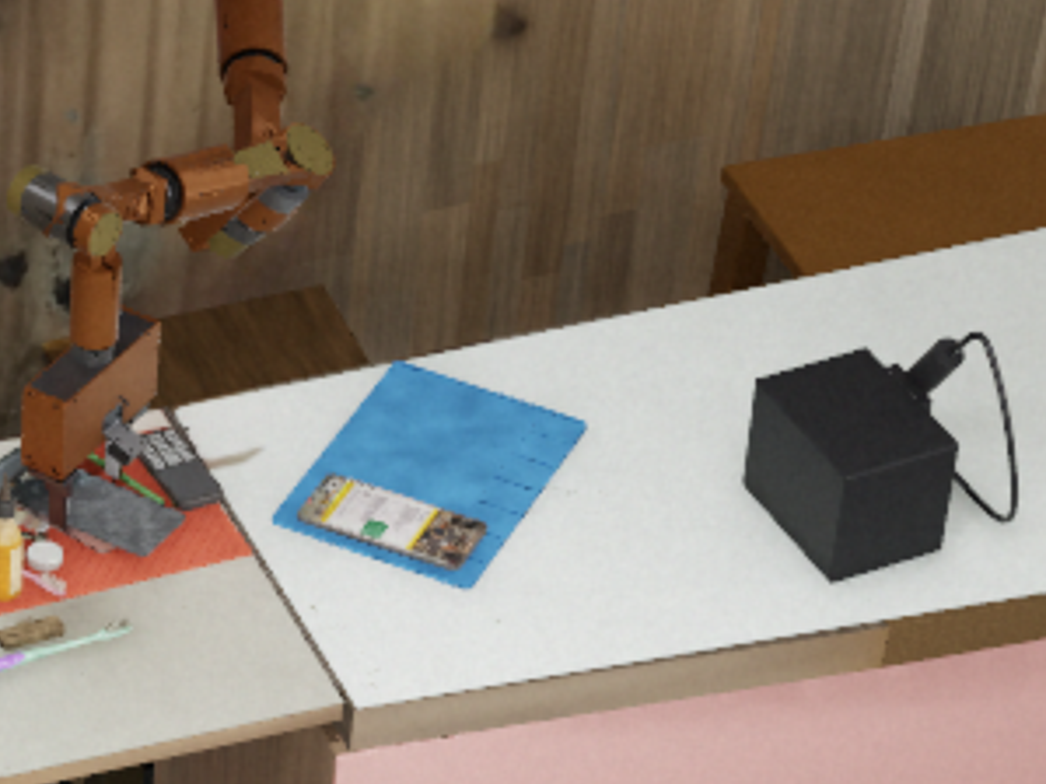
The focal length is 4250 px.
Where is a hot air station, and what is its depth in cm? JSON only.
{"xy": [858, 439], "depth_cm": 378.1}
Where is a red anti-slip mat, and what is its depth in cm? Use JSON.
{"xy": [82, 568], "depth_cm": 378.7}
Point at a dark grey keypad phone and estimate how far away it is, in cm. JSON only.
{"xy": [169, 460], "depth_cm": 389.1}
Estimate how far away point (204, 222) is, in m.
3.945
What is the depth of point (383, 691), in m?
3.683
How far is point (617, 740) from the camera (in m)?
3.795
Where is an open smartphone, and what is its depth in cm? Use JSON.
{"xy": [386, 516], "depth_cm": 385.0}
